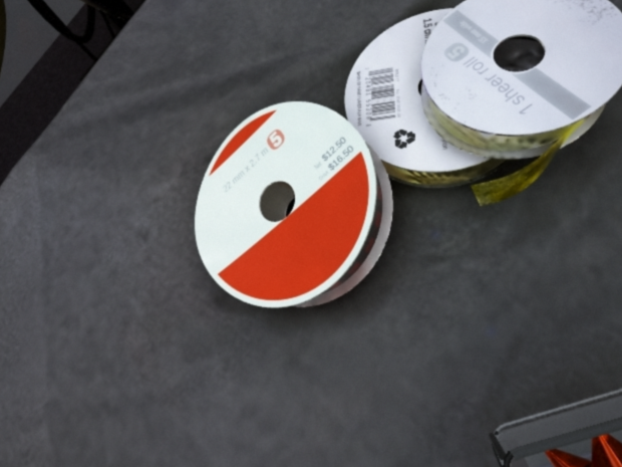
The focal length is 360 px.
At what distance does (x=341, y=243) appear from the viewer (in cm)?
15.1

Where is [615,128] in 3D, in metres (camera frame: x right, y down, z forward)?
(0.146, -0.051, 0.163)

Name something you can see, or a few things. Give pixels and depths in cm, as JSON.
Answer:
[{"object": "white ribbon spool", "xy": [461, 69], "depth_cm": 15.6}]

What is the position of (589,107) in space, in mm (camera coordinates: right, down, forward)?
(108, -48, 132)

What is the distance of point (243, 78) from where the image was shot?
0.252m

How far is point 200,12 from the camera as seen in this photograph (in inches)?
11.67

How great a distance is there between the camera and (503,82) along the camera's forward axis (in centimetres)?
14.8

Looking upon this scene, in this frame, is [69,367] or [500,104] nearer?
[500,104]

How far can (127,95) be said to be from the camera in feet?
0.949

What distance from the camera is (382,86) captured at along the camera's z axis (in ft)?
0.627

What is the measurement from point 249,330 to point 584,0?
0.719 feet

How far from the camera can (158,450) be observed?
187 millimetres

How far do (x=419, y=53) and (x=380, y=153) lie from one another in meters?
0.062

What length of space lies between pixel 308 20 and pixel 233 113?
87 millimetres

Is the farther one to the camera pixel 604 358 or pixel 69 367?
pixel 69 367

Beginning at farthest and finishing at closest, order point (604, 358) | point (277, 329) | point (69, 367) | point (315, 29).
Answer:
point (315, 29) → point (69, 367) → point (277, 329) → point (604, 358)

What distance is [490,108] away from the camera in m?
0.146

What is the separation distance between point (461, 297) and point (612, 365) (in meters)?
0.062
